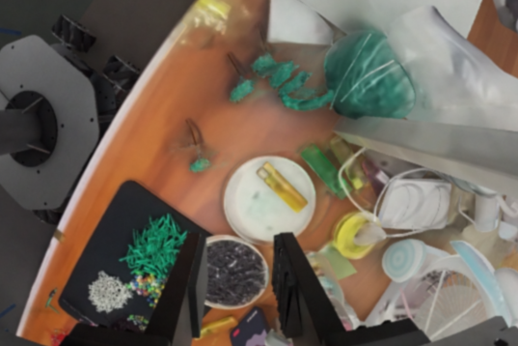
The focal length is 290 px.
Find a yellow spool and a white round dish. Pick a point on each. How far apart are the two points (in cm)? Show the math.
Yellow spool: pixel (363, 239), depth ≈ 35.4 cm
White round dish: pixel (242, 201), depth ≈ 36.7 cm
Difference in the image plane ≈ 17.3 cm
Depth difference = 36.7 - 35.4 = 1.3 cm
Distance = sqrt(difference in the image plane^2 + depth difference^2) = sqrt(17.3^2 + 1.3^2) = 17.3 cm
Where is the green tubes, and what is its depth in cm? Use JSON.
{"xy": [173, 232], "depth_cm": 36.8}
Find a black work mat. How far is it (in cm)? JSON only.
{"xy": [138, 203], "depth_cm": 37.0}
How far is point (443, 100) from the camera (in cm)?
24.5
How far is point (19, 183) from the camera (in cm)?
81.5
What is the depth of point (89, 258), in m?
0.380
